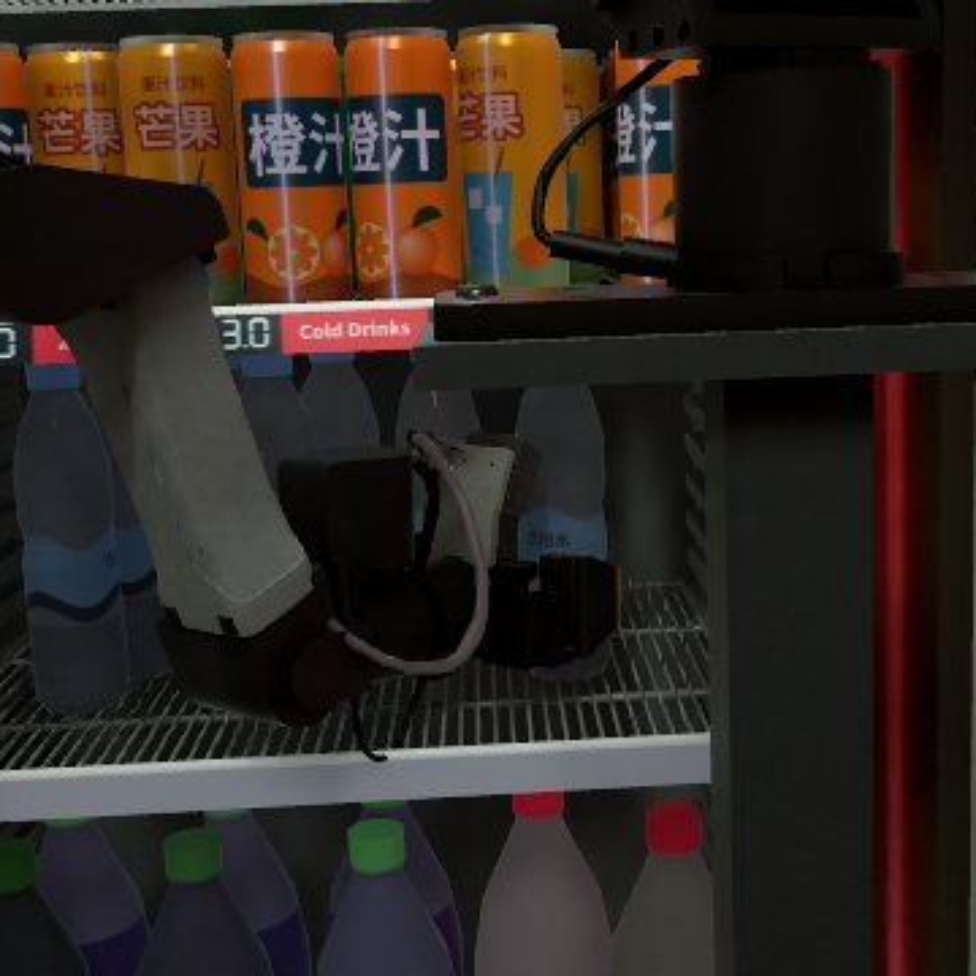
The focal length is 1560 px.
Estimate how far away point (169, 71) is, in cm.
77.8
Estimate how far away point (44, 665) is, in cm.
93.4
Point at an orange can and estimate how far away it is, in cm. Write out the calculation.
Pixel: (399, 109)
Edge pixels: (396, 27), (409, 297)
Size in pixels = sqrt((409 - 396)**2 + (297 - 27)**2) = 270 px
Real size ~ 13.5 cm
Distance from the camera = focal length * real size / size in pixels = 1560 * 13.5 / 270 = 78.0 cm
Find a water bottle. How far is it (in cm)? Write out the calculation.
Pixel: (58, 443)
Edge pixels: (54, 390), (84, 712)
Size in pixels = sqrt((84 - 54)**2 + (712 - 390)**2) = 323 px
Real size ~ 19.4 cm
Distance from the camera = focal length * real size / size in pixels = 1560 * 19.4 / 323 = 93.7 cm
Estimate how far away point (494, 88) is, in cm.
78.8
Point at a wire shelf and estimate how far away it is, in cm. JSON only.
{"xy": [77, 725], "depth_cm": 92.7}
